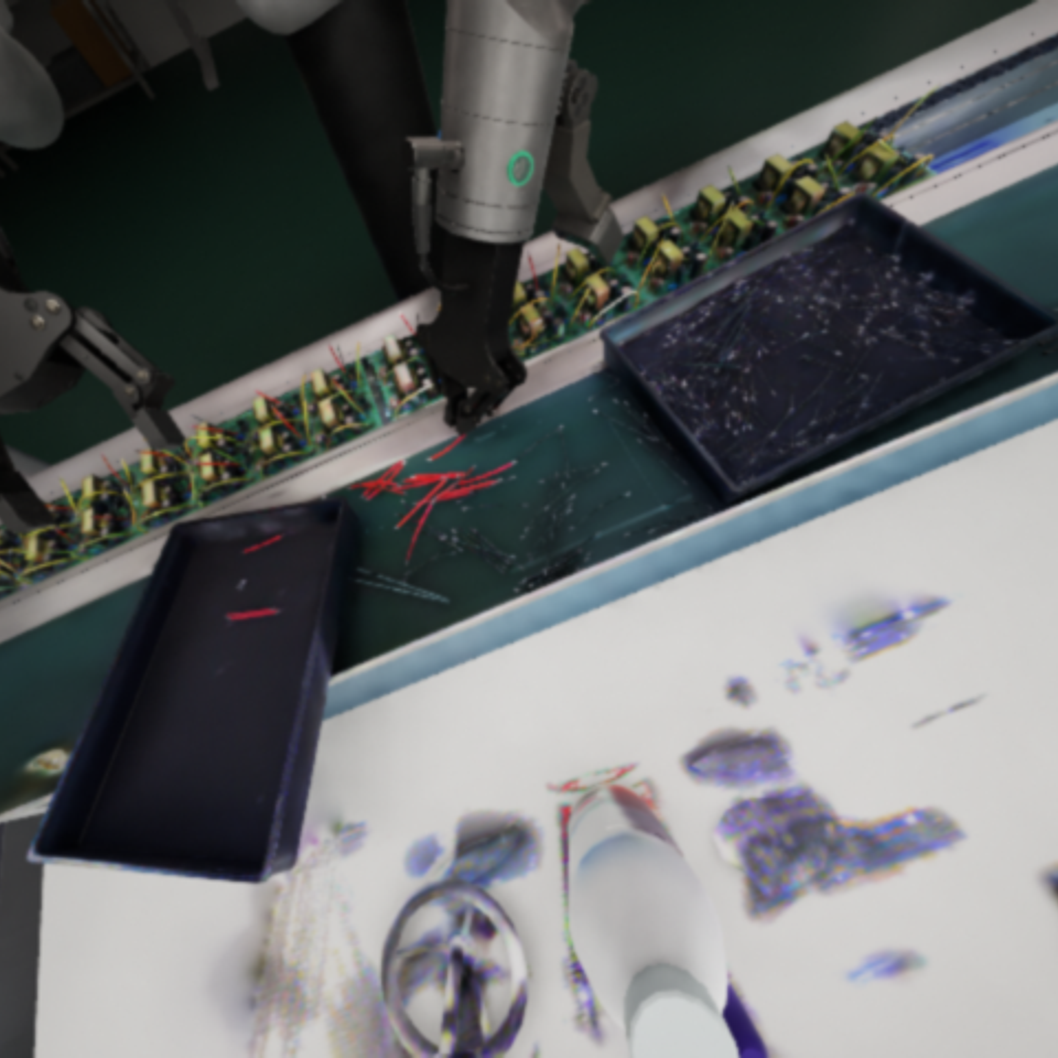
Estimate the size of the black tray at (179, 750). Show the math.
Actual span ≈ 24.5 cm
Edge pixels: (159, 874), (225, 513)
Apparent span = √((225 − 159)² + (874 − 513)²) = 367 px
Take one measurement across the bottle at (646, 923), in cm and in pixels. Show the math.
Actual span ≈ 6.0 cm
Edge pixels: (571, 933), (716, 914)
Apparent span = √((716 − 571)² + (933 − 914)²) = 146 px
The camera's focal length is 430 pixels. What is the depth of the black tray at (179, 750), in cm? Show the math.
Distance = focal length × actual span / apparent span = 430 × 24.5 / 367 = 28.7 cm
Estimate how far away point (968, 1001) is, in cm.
25.6
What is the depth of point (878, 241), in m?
0.34
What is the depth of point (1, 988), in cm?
58.4
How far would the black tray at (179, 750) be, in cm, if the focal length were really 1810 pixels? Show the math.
Distance = focal length × actual span / apparent span = 1810 × 24.5 / 367 = 120.8 cm
